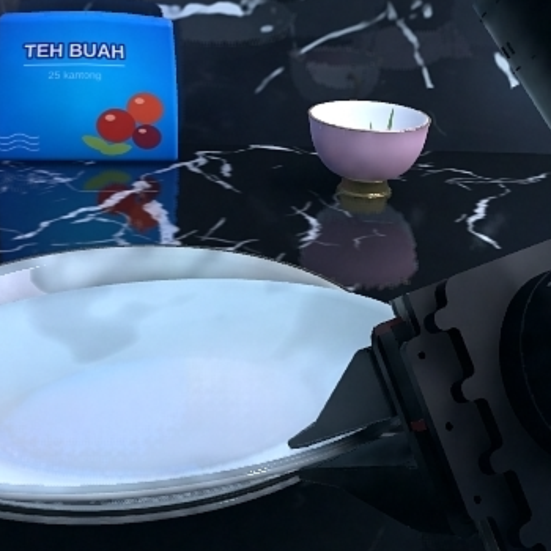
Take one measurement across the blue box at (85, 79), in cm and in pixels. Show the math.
Physical size ≈ 11.9 cm
Edge pixels: (85, 11), (85, 160)
Size in pixels = 160 - 11 = 149 px
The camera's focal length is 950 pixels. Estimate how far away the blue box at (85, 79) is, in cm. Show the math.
Depth = focal length · physical size / size in pixels = 950 · 11.9 / 149 = 75.9 cm
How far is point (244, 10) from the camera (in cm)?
81.2
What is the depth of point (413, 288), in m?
0.58
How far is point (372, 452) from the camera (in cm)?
30.9
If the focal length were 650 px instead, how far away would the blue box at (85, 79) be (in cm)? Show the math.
Depth = focal length · physical size / size in pixels = 650 · 11.9 / 149 = 51.9 cm
